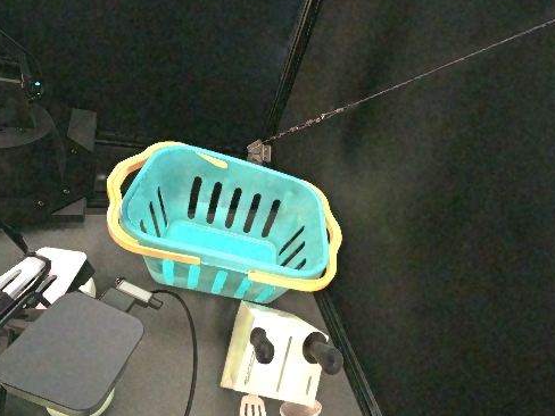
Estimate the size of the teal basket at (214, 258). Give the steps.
Actual size: about 27.4 cm
Opposite edges: (109, 200), (338, 246)
Apparent size = sqrt((338 - 109)^2 + (246 - 200)^2) = 234 px
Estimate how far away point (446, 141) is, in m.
0.28
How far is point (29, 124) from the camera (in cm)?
33.8
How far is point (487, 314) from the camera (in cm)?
24.6
